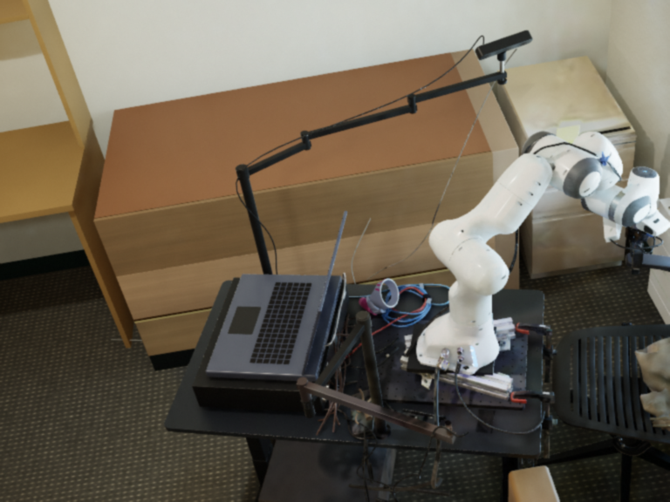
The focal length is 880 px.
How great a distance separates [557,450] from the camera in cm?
300.0

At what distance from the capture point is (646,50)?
326.8 centimetres

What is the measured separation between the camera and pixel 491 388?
231.2 cm

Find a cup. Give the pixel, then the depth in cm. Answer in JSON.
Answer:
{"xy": [375, 301], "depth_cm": 260.0}

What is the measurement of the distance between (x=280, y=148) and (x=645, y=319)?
5.122 feet

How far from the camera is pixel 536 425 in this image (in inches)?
88.98

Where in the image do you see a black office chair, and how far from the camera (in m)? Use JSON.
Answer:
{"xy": [628, 432], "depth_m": 2.503}

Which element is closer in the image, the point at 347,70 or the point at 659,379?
the point at 659,379

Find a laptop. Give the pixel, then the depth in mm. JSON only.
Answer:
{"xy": [256, 345], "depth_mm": 2431}

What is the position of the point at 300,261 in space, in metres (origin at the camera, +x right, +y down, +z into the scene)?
(-0.128, 0.037, 3.276)

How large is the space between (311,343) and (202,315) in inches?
49.35

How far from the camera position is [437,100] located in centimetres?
335.6

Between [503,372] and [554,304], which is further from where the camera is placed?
[554,304]

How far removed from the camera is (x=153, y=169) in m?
3.264

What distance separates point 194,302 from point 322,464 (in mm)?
859

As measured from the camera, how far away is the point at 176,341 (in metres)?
3.480

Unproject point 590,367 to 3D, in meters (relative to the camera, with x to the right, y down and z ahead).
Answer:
(0.789, 0.360, 2.722)

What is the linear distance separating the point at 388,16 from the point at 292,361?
1.707 meters

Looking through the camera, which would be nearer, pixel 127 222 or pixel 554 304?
pixel 127 222

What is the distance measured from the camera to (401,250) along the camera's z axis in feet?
10.797
